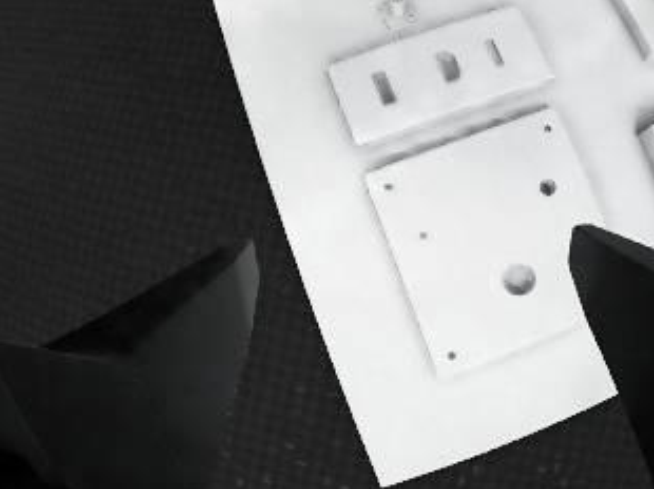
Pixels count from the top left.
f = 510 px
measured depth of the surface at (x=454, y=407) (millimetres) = 244
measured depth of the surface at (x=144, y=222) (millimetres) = 284
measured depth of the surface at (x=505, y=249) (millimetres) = 240
